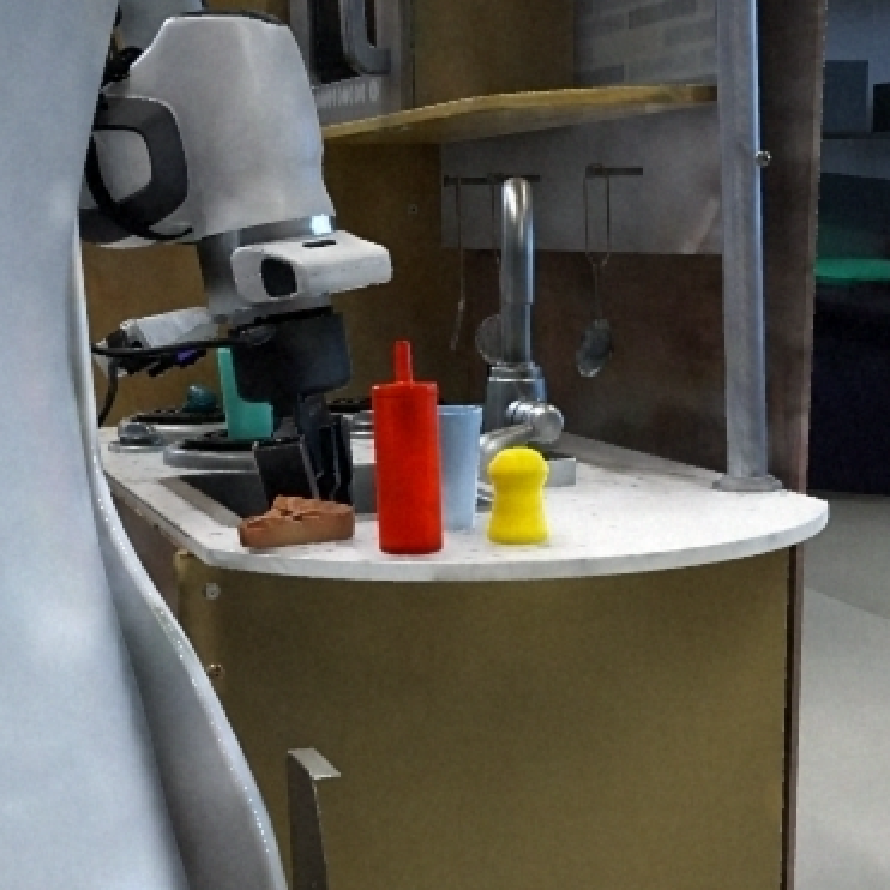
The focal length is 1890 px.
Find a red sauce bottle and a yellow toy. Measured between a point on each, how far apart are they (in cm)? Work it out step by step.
Red sauce bottle: at (401, 449), depth ≈ 98.3 cm
Yellow toy: at (528, 473), depth ≈ 100.8 cm
Difference across the image ≈ 6.8 cm
Depth difference = 100.8 − 98.3 = 2.5 cm
Total distance = √(difference across the image² + depth difference²) = √(6.8² + 2.5²) = 7.2 cm
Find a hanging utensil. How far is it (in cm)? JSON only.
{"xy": [598, 337], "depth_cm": 132.0}
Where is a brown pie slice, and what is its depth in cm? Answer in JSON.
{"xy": [289, 512], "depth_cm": 104.9}
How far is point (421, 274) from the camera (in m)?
1.709
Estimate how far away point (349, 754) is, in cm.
113.6
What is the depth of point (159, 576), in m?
1.173
